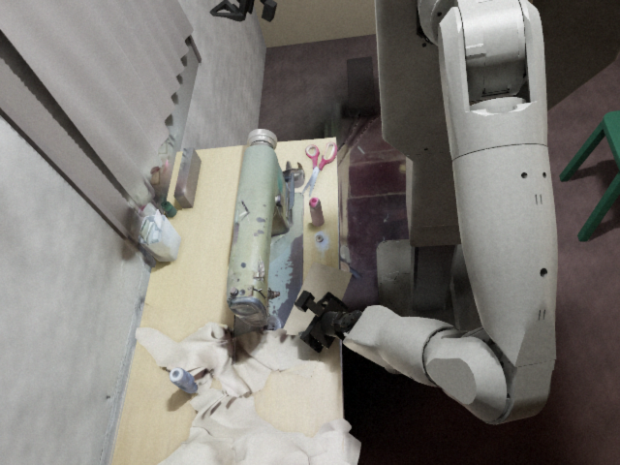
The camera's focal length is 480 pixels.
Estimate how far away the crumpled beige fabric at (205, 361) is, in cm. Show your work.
Physical size ≈ 38.6 cm
Opposite edges: (153, 356), (296, 370)
Apparent size = √((296 − 153)² + (370 − 356)²) = 144 px
Distance from the camera = focal length × physical size / apparent size = 480 × 38.6 / 144 = 128.7 cm
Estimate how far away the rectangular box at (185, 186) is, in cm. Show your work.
Physical size ≈ 20.3 cm
Opposite edges: (182, 208), (193, 147)
Apparent size = √((193 − 182)² + (208 − 147)²) = 62 px
Distance from the camera = focal length × physical size / apparent size = 480 × 20.3 / 62 = 157.2 cm
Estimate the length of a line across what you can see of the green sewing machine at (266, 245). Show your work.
Physical size ≈ 48.4 cm
Opposite edges: (261, 332), (272, 149)
Apparent size = √((272 − 261)² + (332 − 149)²) = 183 px
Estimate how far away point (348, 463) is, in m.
1.051
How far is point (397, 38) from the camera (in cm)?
75.3
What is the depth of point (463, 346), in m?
0.632
